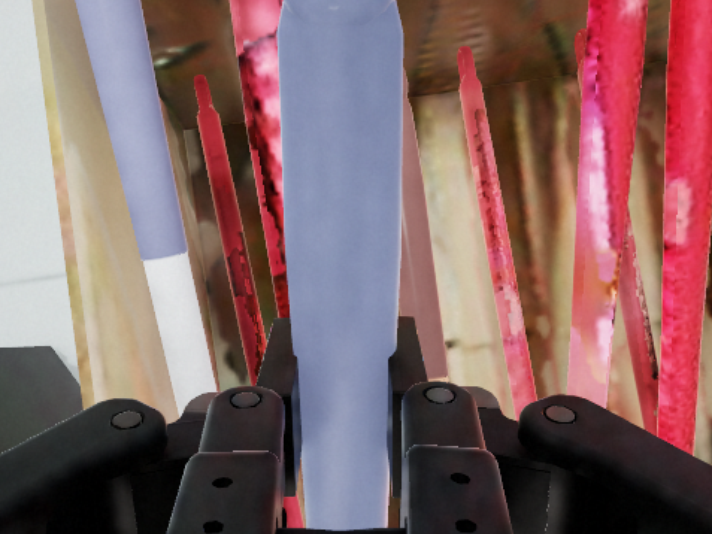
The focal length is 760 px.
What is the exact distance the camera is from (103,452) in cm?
10.9

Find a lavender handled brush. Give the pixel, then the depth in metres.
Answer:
(121,102), 0.261 metres

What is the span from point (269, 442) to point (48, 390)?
814 millimetres

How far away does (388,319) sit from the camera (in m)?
0.14

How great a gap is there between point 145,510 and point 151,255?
6.53 inches

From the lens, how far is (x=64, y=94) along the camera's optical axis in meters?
0.27

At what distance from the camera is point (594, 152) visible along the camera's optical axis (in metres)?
0.28

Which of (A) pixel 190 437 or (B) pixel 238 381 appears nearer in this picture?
(A) pixel 190 437

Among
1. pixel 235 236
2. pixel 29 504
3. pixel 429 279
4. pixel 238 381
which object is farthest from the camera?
pixel 238 381

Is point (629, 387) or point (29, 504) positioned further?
point (629, 387)

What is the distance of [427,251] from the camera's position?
35.3 centimetres

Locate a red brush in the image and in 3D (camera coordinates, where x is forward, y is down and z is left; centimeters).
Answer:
(705,45), at (28.4, -8.2, -13.0)

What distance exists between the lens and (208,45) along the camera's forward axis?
0.39 meters

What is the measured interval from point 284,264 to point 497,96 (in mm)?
306

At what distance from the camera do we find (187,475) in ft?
0.31

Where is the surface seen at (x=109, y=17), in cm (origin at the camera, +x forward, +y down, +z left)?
(25.5, -8.4, 8.2)

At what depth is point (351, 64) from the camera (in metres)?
0.12

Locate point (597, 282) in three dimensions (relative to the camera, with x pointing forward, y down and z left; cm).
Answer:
(29.8, 0.6, -9.4)

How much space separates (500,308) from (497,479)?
1.068ft
